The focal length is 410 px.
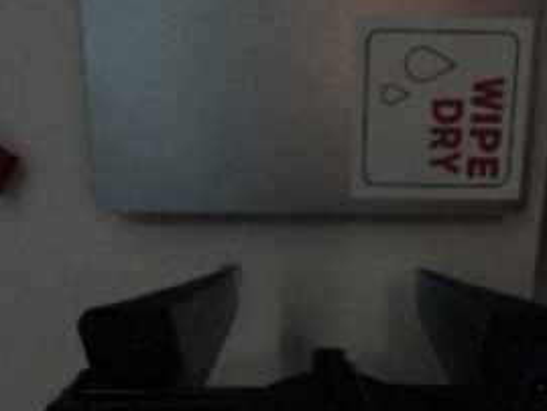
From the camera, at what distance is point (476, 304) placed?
12.8 centimetres

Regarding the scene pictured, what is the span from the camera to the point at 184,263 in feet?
0.815

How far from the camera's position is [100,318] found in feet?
0.437

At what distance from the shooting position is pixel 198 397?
13.0 centimetres

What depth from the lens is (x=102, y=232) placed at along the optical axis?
0.252 meters

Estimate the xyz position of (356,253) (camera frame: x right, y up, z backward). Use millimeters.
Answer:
(52, -29, -236)

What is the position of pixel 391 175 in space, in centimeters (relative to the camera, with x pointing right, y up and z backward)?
(6.4, 1.4, -20.8)

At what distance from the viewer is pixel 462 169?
8.01 inches

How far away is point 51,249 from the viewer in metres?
0.257

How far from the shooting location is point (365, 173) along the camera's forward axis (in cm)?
20.9

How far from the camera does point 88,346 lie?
5.43 inches

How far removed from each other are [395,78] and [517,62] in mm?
62

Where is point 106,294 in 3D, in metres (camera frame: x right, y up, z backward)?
(-0.095, -0.054, -0.255)

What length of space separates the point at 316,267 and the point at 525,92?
14.5 centimetres
